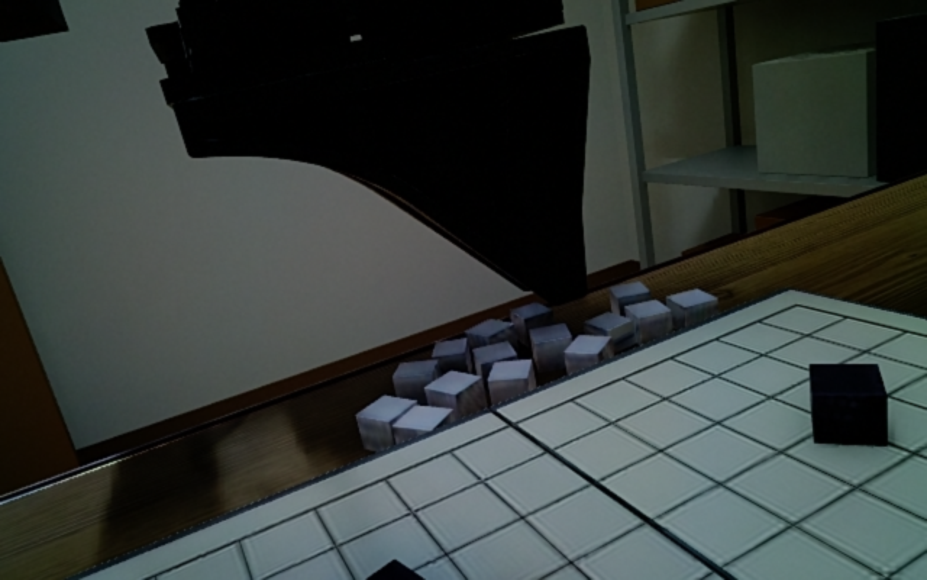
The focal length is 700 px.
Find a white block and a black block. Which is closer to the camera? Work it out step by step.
White block: pixel (381, 429), depth ≈ 17.2 cm
Black block: pixel (835, 403), depth ≈ 11.6 cm
Depths: 11.6 < 17.2
Answer: black block
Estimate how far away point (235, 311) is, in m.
2.002
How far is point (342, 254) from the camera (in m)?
2.113
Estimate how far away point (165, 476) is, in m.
0.185
